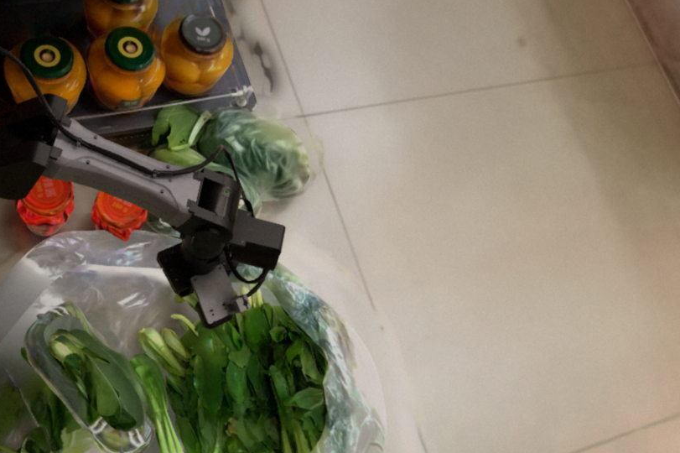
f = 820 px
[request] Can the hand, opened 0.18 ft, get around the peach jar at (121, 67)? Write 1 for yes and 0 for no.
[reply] 0
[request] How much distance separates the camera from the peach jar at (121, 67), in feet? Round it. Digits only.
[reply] 4
